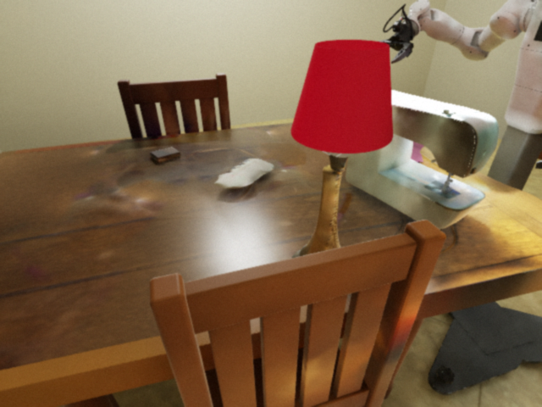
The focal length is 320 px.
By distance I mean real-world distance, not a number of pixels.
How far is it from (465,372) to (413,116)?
1126 millimetres

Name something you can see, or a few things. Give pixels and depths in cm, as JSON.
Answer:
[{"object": "rope wrapped lamp", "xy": [332, 93], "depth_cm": 46.4}, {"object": "white ridged block", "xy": [258, 168], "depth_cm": 103.7}, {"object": "white sewing machine", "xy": [429, 199], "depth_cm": 80.1}, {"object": "small dark rectangular block", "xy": [157, 154], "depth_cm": 119.5}]

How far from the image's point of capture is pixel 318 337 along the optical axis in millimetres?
549

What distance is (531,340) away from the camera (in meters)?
1.41

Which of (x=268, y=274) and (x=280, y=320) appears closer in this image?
(x=268, y=274)

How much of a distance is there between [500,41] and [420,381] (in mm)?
1398

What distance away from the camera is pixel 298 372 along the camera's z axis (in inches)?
35.50

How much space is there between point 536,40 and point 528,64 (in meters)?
0.07

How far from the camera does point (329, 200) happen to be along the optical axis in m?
0.61

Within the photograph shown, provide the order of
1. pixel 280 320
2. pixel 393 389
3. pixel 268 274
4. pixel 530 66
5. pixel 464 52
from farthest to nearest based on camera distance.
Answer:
pixel 464 52 > pixel 393 389 > pixel 530 66 > pixel 280 320 > pixel 268 274

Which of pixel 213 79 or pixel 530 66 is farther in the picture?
pixel 213 79

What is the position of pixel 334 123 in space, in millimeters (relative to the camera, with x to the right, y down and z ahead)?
(93, -119, 476)

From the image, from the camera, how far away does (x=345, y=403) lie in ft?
2.37

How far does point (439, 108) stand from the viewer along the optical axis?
75.9 cm

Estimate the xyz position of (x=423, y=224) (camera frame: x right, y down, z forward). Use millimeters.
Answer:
(233, 32, 490)

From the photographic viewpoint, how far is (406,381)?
133.0 cm

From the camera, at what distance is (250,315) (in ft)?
1.49

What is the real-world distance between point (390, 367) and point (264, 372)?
10.96 inches
